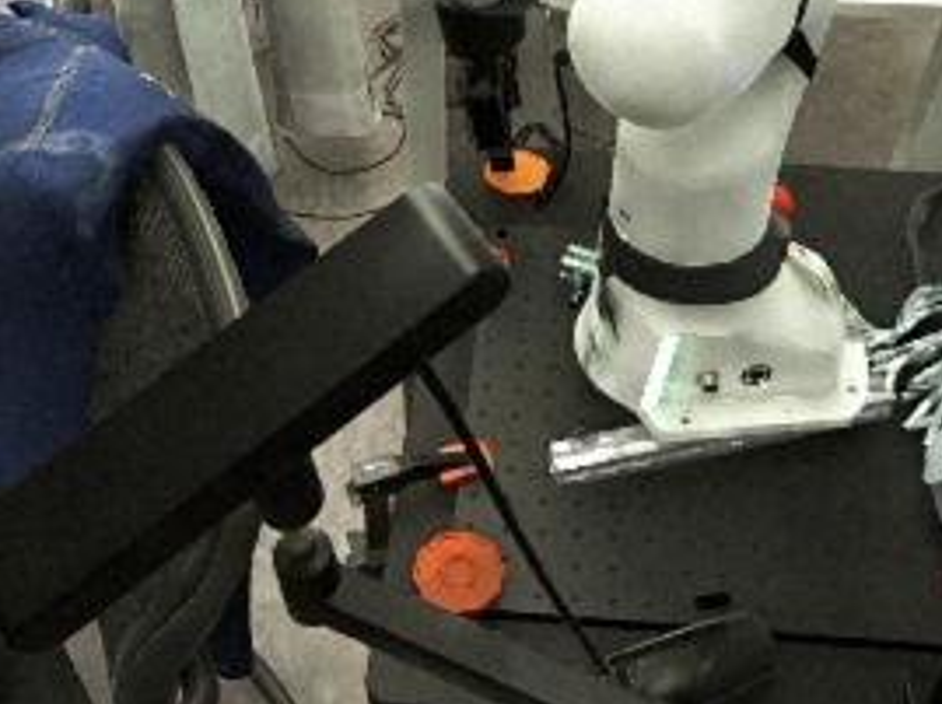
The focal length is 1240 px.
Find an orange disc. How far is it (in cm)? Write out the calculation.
Location: (467, 576)
Edges: (414, 574), (504, 574)
Span in the image = 504 - 414 = 90 px
Real span ~ 6.2 cm
Distance = focal length * real span / span in the image = 1240 * 6.2 / 90 = 85.4 cm
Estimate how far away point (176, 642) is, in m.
0.850
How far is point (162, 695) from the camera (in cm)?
91.1
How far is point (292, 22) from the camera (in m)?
2.021
